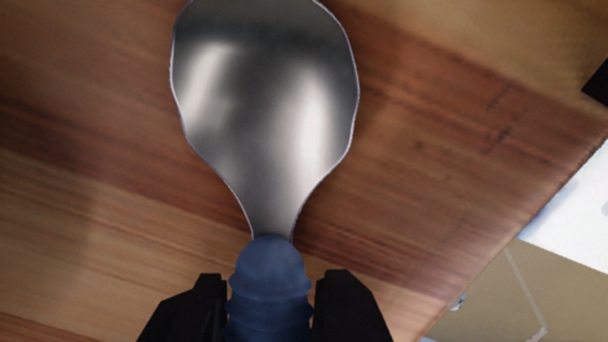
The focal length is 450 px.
Question: Given the blue handled spoon located at x=275, y=92 and the point at x=408, y=169, return the one closer to the camera.
Answer: Between the blue handled spoon located at x=275, y=92 and the point at x=408, y=169, the one that comes first in depth is the blue handled spoon located at x=275, y=92.

Question: Depth of the point at x=397, y=198 from the viewer in cm?
Answer: The point at x=397, y=198 sits 10.4 centimeters from the camera.

Question: I'm wondering how far the blue handled spoon located at x=275, y=92 is from the point at x=397, y=198. In cm, please.
Answer: Straight-line distance, the point at x=397, y=198 to the blue handled spoon located at x=275, y=92: 4.2 centimeters.

Question: Quick one: depth of the point at x=393, y=227 in cm?
Answer: As far as I can tell, the point at x=393, y=227 is 10.9 centimeters from the camera.

